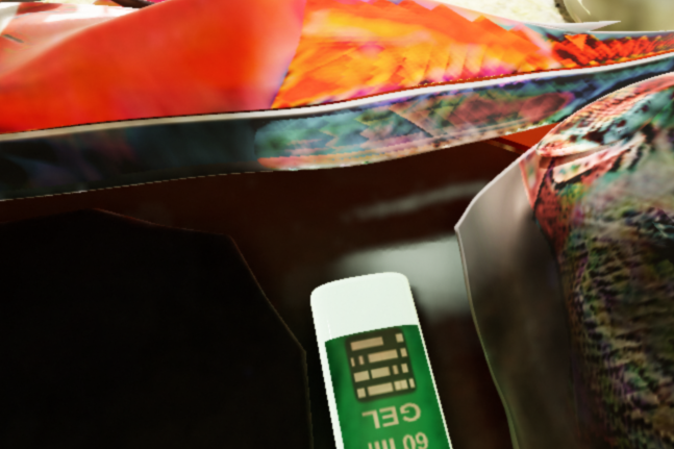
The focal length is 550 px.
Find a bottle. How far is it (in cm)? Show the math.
Pixel: (398, 430)
Opposite edges: (330, 415), (438, 393)
Apparent size = sqrt((438 - 330)**2 + (415 - 393)**2) = 110 px
True size ~ 3.9 cm
Depth = focal length * true size / apparent size = 550 * 3.9 / 110 = 19.5 cm
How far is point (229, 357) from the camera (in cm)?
17.8
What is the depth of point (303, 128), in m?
0.159
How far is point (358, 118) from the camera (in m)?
0.163
